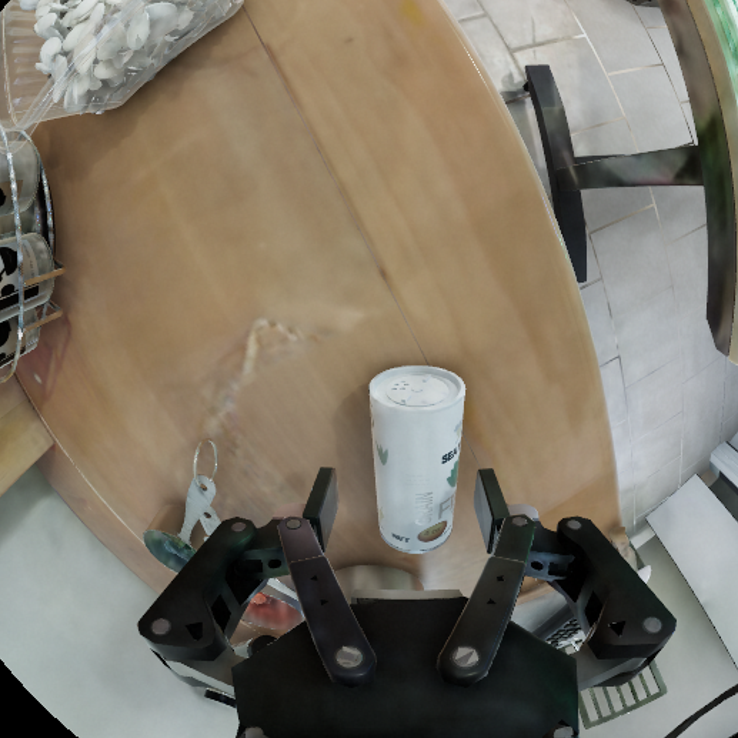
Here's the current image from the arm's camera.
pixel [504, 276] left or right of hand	right
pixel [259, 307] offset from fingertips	left 70 millimeters / up 79 millimeters / forward 17 millimeters
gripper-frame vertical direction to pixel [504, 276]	up
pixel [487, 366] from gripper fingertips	68 millimeters
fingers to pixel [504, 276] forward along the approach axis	18 millimeters
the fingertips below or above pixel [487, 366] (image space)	below
